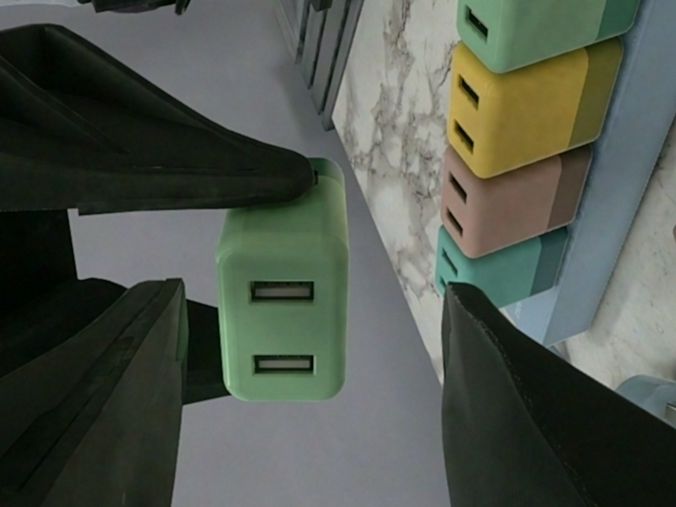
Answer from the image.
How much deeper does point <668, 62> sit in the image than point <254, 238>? Around 3.5 inches deeper.
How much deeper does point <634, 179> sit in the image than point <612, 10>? Around 2.6 inches deeper.
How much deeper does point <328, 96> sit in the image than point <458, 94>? Around 17.4 inches deeper.
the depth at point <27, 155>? 5.3 inches, roughly.
